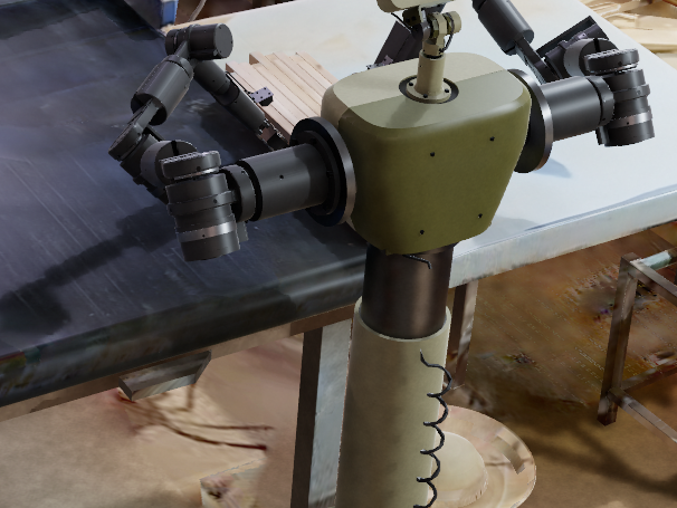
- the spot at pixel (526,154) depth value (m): 3.50
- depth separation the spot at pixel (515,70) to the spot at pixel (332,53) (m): 0.86
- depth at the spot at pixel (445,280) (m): 3.52
